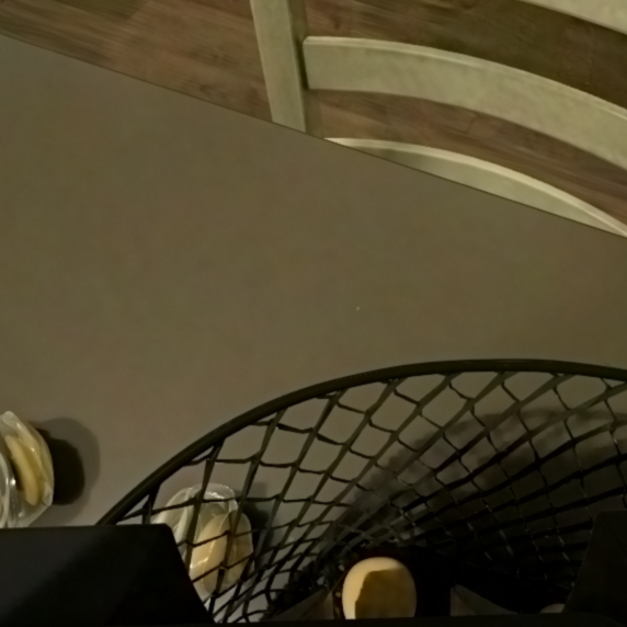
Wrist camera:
[INFO] viewer distance to point (374,116): 157.5 centimeters
[INFO] direct distance the black mesh basket at (415,559)–point (171,232): 18.0 centimeters
[INFO] which nearer point (508,147) or the black mesh basket at (415,559): the black mesh basket at (415,559)
